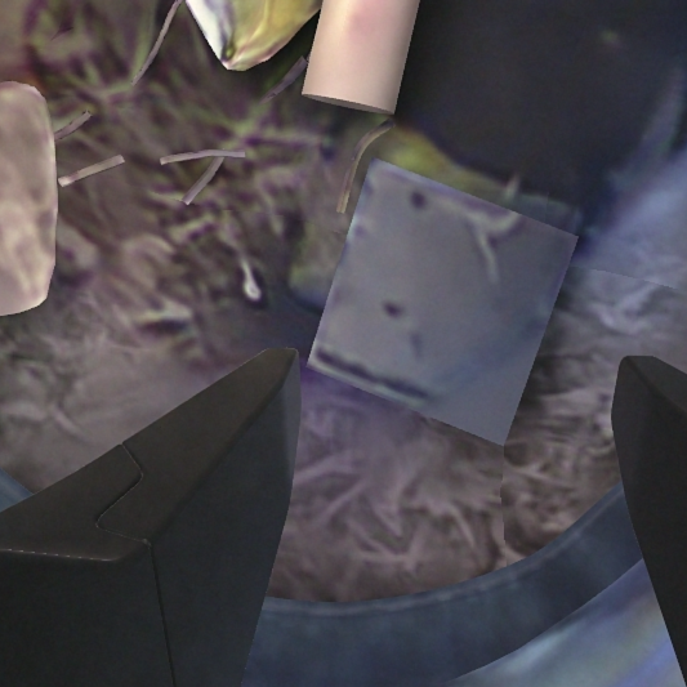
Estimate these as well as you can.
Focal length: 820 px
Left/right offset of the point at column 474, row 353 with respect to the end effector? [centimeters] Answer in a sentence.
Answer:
Lining my fingers up with the point at column 474, row 353 takes a sideways move of 2.3 cm right.
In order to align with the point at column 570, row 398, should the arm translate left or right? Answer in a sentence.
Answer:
Relative to the gripper, the point at column 570, row 398 is on the right.
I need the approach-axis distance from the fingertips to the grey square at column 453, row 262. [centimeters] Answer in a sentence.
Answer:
Ignoring sideways offset, the grey square at column 453, row 262 is ahead of the fingertips along the gripper's axis by 22.5 cm.
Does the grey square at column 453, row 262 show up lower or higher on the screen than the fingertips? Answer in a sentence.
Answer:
In the frame, the grey square at column 453, row 262 appears higher than the fingertips.
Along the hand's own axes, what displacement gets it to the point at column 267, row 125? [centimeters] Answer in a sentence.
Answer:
Using the gripper's own axes, the move from the fingertips to the point at column 267, row 125 is 7.1 cm left, 2.8 cm down and 28.0 cm forward.
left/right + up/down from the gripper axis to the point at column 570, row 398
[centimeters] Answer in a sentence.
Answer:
The sideways and vertical offset from the gripper's axis to the point at column 570, row 398 is 7.2 cm right and 14.3 cm down.
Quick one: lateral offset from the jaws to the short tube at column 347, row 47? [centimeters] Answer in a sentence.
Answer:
With respect to the gripper tips, the lateral displacement of the short tube at column 347, row 47 is 3.2 cm left.
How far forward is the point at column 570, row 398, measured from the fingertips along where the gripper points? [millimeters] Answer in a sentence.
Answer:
The forward distance from the fingertips along the gripper's pointing direction to the point at column 570, row 398 is 235 mm.
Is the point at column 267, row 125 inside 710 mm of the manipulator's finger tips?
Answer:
Yes.
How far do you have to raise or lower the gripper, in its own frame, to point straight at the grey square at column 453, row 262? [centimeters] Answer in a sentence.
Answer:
In gripper coordinates, the vertical correction needed to align with the grey square at column 453, row 262 is 7.1 cm down.
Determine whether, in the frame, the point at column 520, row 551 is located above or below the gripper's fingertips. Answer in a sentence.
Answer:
In the frame, the point at column 520, row 551 is below the gripper's fingertips.
